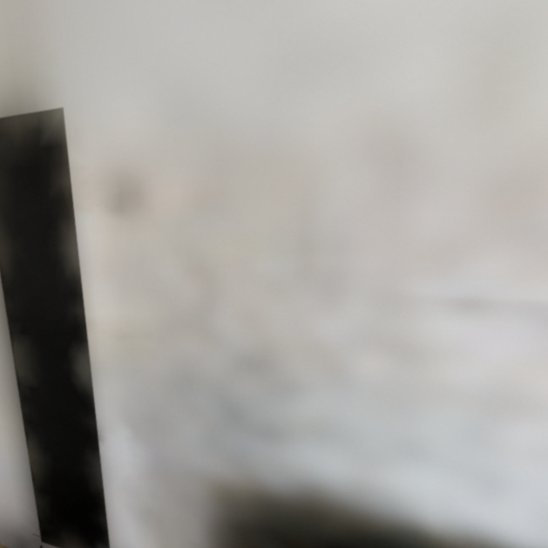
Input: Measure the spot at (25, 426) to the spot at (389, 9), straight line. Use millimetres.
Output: About 1689 millimeters.
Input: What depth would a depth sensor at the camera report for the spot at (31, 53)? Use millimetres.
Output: About 766 millimeters.
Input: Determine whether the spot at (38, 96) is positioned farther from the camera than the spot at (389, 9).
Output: Yes.
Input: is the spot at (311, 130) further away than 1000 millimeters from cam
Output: No.
